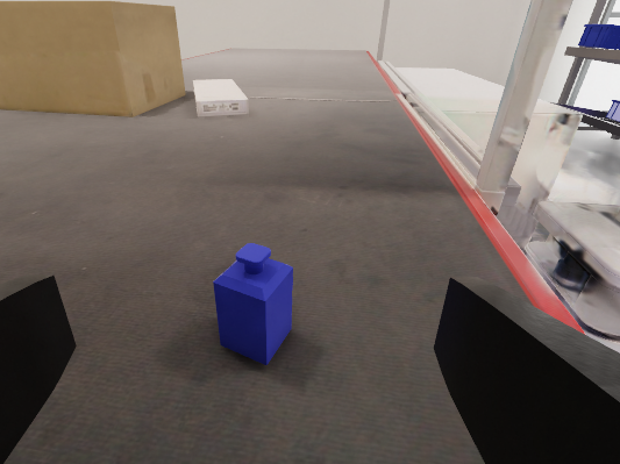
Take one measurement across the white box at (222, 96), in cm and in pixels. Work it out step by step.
True span ≈ 14.5 cm
Edge pixels: (195, 98), (245, 96)
Span in the image = sqrt((245 - 195)^2 + (98 - 96)^2) = 50 px
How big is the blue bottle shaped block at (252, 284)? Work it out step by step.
True span ≈ 9.5 cm
Edge pixels: (250, 358), (254, 243)
Span in the image = sqrt((254 - 250)^2 + (358 - 243)^2) = 115 px
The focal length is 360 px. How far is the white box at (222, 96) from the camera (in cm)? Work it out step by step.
Depth = focal length * true span / span in the image = 360 * 14.5 / 50 = 104.4 cm
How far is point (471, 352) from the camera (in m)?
0.068
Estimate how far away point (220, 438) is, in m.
0.236
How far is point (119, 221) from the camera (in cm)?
49.0
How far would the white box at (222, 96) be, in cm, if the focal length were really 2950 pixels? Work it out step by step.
Depth = focal length * true span / span in the image = 2950 * 14.5 / 50 = 855.5 cm
